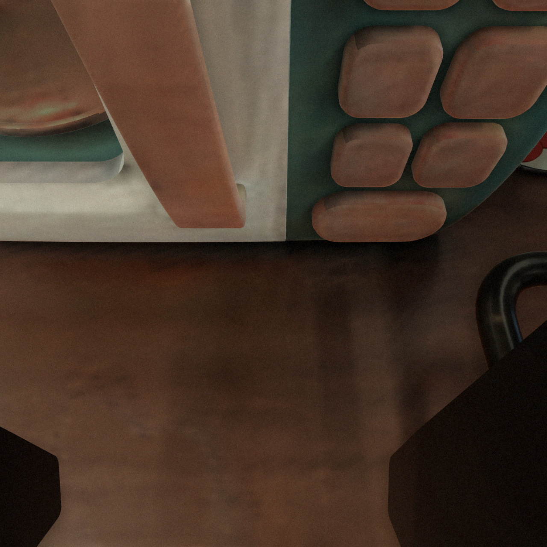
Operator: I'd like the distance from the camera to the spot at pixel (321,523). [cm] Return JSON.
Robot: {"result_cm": 10.6}
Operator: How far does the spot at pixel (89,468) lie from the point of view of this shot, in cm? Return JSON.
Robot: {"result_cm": 11.3}
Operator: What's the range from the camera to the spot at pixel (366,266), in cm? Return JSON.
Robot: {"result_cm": 14.1}
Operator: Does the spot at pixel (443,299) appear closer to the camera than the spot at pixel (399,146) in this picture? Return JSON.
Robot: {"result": false}
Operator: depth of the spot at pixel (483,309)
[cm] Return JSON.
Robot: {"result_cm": 9.1}
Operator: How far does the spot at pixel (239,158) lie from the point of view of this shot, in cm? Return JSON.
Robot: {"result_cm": 10.3}
